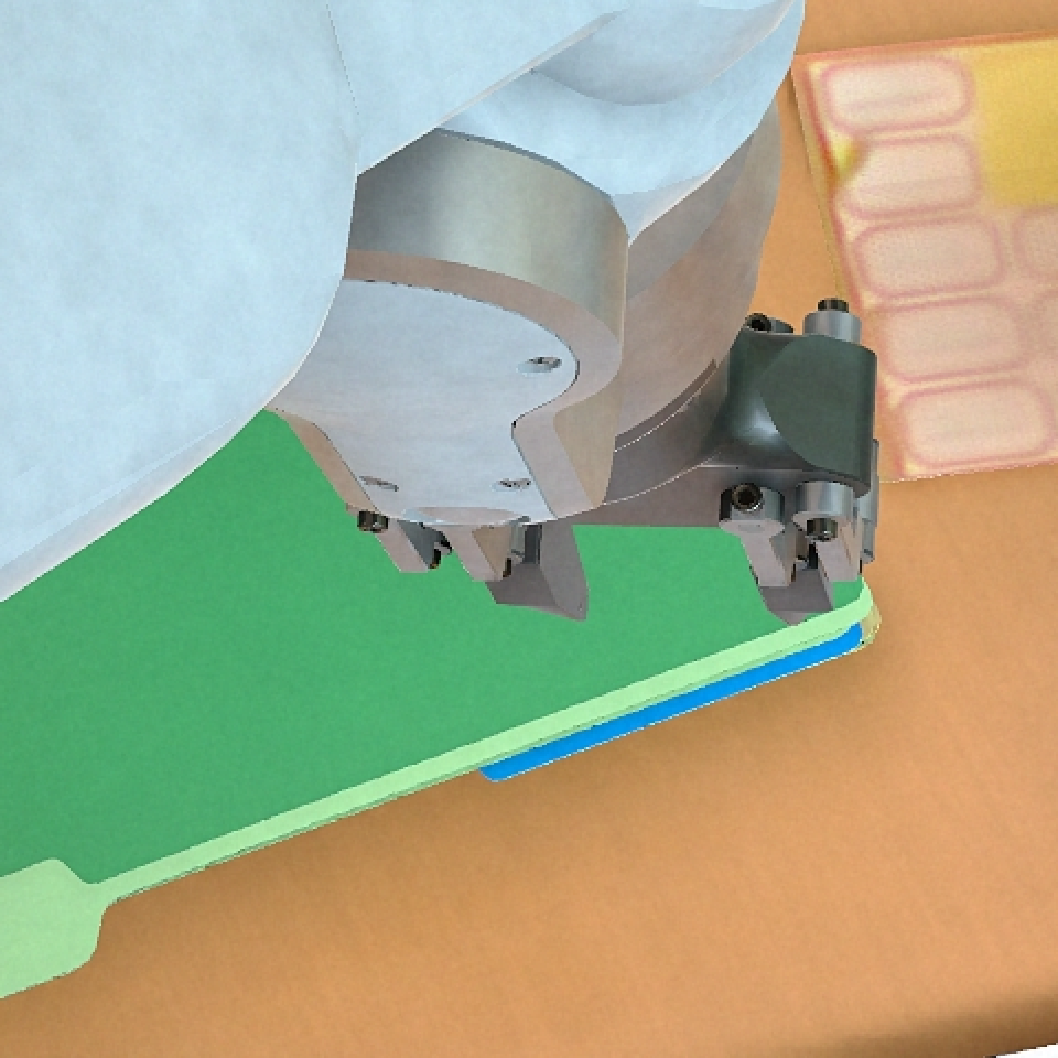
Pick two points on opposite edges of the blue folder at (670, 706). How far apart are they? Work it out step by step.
Real size ~ 9.7 cm
Edge pixels: (487, 777), (861, 634)
Apparent size = sqrt((861 - 487)**2 + (777 - 634)**2) = 400 px
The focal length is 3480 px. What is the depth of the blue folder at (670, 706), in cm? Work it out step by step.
Depth = focal length * real size / apparent size = 3480 * 9.7 / 400 = 84.4 cm
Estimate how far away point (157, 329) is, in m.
0.314
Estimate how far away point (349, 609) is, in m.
0.847
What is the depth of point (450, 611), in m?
0.845
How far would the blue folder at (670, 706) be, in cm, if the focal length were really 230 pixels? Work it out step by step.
Depth = focal length * real size / apparent size = 230 * 9.7 / 400 = 5.6 cm
